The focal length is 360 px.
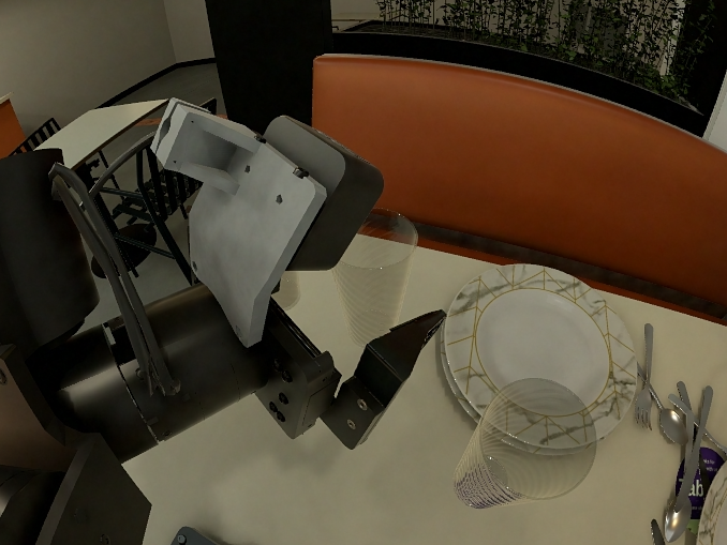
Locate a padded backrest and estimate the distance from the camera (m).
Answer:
(654, 195), 0.652 m

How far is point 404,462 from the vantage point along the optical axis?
319 millimetres

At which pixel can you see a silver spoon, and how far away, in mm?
[670, 423], 306 mm

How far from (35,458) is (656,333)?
0.626 m

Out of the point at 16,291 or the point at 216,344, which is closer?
the point at 16,291

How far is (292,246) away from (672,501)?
0.465 metres

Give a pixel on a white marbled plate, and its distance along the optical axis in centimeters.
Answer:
(460, 397), 34.1 centimeters

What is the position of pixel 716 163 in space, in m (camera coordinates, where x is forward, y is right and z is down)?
(0.541, 0.844, -0.268)

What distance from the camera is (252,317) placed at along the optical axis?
0.374 feet

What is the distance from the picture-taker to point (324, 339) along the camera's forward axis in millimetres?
420

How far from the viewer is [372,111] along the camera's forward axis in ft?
2.622

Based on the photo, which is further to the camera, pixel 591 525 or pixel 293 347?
pixel 591 525

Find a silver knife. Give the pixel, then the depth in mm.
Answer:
(656, 536), 219 mm

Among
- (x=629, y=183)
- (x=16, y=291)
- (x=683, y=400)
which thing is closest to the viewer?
(x=16, y=291)

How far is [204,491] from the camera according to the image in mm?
292

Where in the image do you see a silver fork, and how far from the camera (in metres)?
(643, 395), 0.337 metres

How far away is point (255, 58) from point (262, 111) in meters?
0.179

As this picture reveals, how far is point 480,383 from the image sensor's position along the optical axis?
1.149 feet

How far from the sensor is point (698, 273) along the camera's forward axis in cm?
68.7

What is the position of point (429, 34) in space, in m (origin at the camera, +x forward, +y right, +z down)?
(0.897, 0.195, -0.703)

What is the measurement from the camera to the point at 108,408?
0.098 m

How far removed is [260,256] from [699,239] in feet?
3.450
